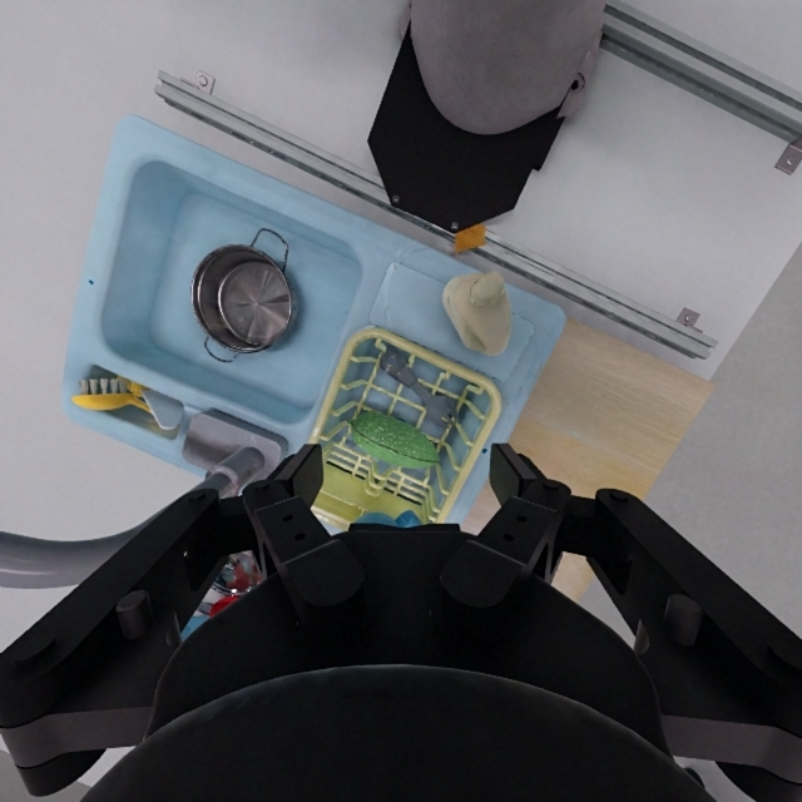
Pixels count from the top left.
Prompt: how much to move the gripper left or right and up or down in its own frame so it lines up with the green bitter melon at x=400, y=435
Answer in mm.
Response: left by 6 millimeters, then down by 39 millimeters

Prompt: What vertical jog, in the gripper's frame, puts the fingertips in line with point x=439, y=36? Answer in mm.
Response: up by 278 millimeters

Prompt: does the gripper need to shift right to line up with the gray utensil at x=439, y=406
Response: yes

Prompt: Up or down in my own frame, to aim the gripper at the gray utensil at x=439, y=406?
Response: down

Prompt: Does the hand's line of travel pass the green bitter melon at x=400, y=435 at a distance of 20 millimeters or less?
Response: no

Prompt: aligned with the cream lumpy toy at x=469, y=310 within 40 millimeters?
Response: no

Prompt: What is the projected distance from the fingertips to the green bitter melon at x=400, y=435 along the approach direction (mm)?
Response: 135 millimeters

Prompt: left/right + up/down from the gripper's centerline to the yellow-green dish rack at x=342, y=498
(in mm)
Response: left by 59 millimeters, then down by 93 millimeters

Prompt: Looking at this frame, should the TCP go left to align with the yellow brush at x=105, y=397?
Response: yes

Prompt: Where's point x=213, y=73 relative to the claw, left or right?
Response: left

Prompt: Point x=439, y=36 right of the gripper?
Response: yes

